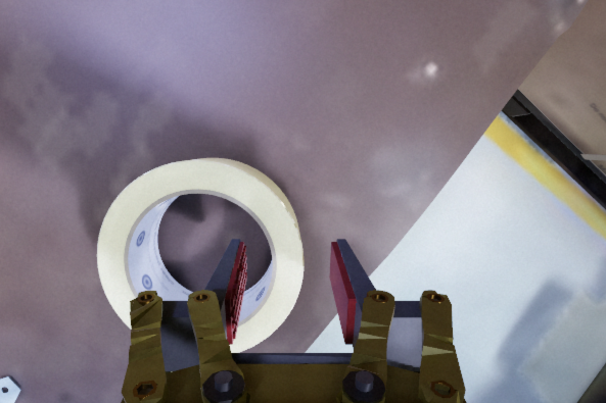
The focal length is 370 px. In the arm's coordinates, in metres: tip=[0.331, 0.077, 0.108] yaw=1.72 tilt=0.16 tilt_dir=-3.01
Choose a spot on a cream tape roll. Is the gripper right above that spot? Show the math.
Cream tape roll: pixel (141, 262)
Where the gripper would land: (287, 239)
Offset right in the image ≈ -0.084 m
Offset up in the image ≈ -0.007 m
Image right, in the arm's axes = (cos(yaw), sin(yaw)) = (cos(1.72), sin(1.72)) = (-0.149, 0.989)
Image up, in the arm's axes = (-sin(yaw), cos(yaw)) = (-0.989, -0.149)
Move = offset right × image right + offset up × image up = -0.084 × (-0.149, 0.989) + (-0.007) × (-0.989, -0.149) = (0.019, -0.082) m
Goal = tip + move = (0.331, 0.077) + (0.019, -0.082) = (0.350, -0.005) m
Distance to move = √(0.019² + (-0.082)²) = 0.084 m
Lined up (within 0.02 m)? 0.084 ≥ 0.02, so no
